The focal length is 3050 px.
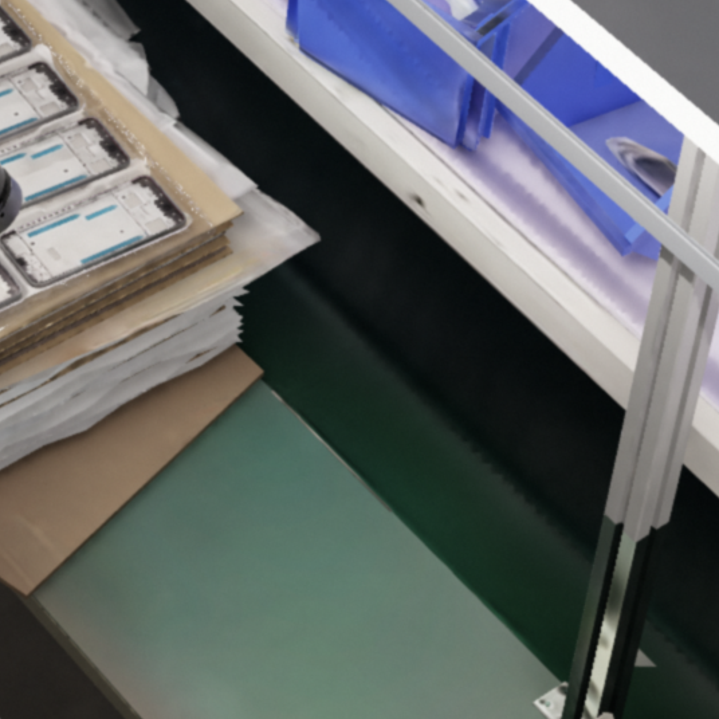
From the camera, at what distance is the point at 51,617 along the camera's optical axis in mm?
2874

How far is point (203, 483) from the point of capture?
2.990 metres

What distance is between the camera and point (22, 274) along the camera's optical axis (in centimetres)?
285.6

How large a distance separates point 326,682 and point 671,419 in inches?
21.59

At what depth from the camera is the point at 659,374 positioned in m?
2.413

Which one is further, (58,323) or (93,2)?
(93,2)

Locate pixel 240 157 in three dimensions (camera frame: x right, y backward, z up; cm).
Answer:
(-12.8, -329.4, 21.8)

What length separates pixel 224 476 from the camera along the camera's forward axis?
2.998 meters

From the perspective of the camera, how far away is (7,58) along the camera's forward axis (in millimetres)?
3050

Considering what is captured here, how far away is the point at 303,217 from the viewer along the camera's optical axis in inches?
127.61

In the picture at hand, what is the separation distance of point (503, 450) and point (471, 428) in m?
0.041

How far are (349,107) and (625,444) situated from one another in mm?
417

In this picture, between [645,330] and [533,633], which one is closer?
[645,330]

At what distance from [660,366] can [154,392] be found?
2.570ft

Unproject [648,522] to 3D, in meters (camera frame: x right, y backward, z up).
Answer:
(0.241, -2.550, -0.136)

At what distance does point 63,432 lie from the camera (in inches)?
118.01

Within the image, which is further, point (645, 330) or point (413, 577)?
point (413, 577)
